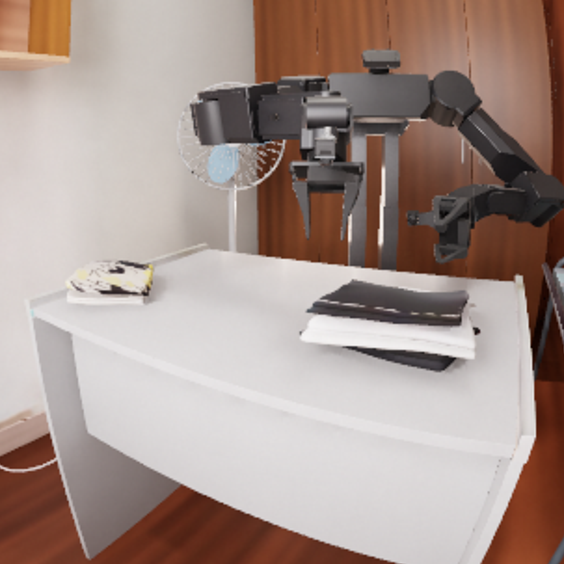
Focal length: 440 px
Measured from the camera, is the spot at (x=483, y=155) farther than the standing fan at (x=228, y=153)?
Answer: no
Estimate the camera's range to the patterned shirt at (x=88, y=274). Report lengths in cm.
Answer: 80.0
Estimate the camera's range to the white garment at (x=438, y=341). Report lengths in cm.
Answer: 51.5
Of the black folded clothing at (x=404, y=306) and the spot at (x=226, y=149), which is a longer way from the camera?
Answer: spot at (x=226, y=149)
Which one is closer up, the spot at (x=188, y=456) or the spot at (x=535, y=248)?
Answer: spot at (x=188, y=456)
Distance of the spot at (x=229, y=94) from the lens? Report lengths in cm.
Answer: 72.1
